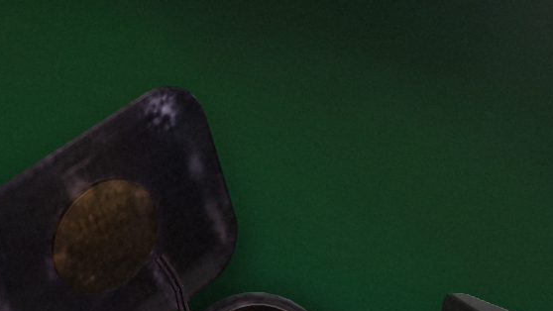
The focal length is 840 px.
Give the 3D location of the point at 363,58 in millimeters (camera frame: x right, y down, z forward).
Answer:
(18, -20, 184)

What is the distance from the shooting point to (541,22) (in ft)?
0.650

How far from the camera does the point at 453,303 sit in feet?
0.355

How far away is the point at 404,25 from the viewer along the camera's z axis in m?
0.191

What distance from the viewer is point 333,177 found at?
16.6 centimetres

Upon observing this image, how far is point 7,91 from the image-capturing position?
16.3 cm

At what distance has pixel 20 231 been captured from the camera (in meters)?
0.109

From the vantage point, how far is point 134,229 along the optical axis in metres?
0.121

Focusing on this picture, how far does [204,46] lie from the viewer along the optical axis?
17.8 cm

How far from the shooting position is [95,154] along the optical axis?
0.113 m
